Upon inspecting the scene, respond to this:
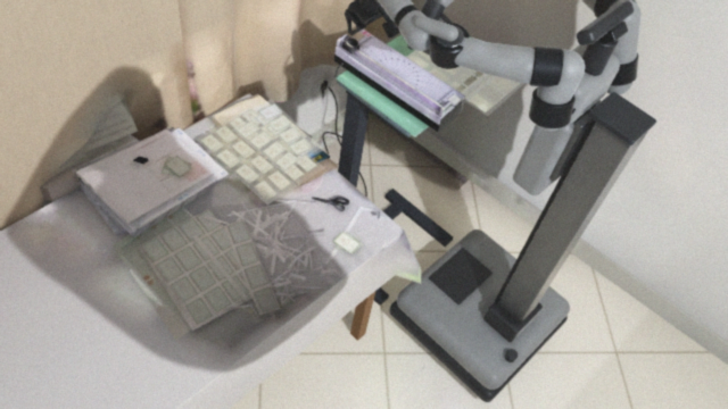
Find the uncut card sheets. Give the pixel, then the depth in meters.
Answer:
(188,258), 1.931 meters

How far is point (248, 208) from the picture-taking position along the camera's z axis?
206.6 cm

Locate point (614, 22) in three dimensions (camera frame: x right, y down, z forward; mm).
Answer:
(558, -406, 1570)

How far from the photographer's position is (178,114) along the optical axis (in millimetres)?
2175

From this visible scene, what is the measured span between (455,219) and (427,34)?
1.480 m

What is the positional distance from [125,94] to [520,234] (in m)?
1.710

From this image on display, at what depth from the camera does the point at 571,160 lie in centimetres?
182.7

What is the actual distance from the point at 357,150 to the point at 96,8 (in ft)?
2.856

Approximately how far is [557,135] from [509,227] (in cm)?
127.5

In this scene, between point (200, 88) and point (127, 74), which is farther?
point (200, 88)

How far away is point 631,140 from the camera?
1640 mm

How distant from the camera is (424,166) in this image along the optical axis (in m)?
3.146

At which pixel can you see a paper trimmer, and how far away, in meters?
[419,82], 1.980 meters

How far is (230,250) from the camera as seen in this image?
196.0 cm

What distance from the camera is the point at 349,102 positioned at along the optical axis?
82.46 inches

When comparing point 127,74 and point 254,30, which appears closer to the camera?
point 127,74

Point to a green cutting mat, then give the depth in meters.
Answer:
(415, 126), 1.968 meters

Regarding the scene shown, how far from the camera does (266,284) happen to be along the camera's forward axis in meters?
1.909

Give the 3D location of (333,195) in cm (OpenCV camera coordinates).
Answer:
(-9.1, -2.6, 212.8)

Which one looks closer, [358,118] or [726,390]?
[358,118]
